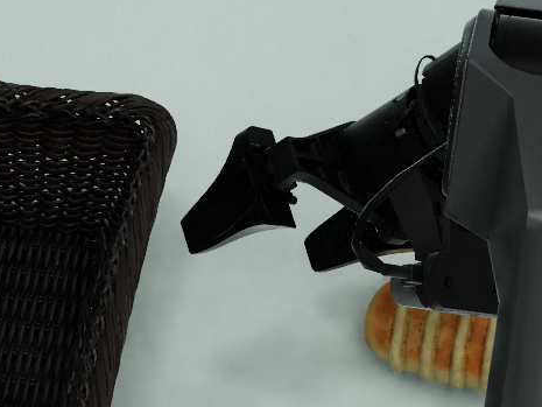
- distance from camera to point x=213, y=97: 1280 mm
- range point x=391, y=248 to point x=154, y=338: 160 mm
- lens-to-point x=154, y=338 distance: 1157 mm
